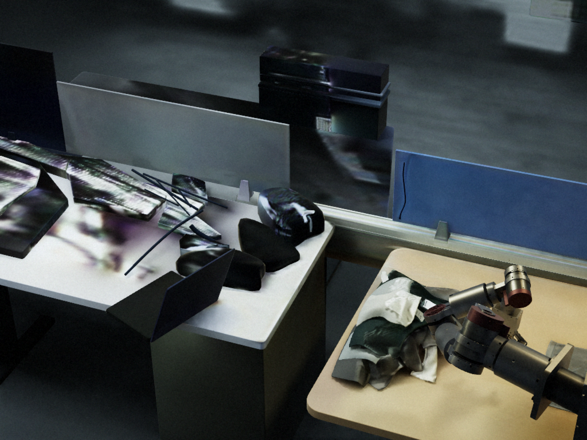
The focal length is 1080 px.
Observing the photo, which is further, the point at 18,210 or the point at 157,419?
the point at 157,419

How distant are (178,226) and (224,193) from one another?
325mm

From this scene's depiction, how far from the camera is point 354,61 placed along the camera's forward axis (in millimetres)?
4573

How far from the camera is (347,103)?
4.568m

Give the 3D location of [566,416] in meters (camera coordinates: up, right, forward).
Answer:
(-0.588, 0.815, 3.237)

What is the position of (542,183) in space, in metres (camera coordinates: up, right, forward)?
(0.124, 0.832, 3.631)

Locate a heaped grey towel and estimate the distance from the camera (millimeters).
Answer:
[411, 360], 3378 millimeters

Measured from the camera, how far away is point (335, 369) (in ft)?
11.155

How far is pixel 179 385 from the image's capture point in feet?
12.606

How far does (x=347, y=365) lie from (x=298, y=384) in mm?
747

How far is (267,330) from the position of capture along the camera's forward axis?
3483 millimetres

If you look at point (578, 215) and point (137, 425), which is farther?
point (137, 425)

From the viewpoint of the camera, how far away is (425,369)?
3.396 metres

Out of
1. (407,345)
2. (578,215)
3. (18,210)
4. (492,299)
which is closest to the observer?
(492,299)

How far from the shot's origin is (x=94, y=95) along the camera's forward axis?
13.579 feet

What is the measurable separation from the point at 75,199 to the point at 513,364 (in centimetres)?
198.0

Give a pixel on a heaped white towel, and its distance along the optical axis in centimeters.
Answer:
(403, 283), 358.2 centimeters

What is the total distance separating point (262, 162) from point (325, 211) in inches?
11.64

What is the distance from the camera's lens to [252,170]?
4055 mm
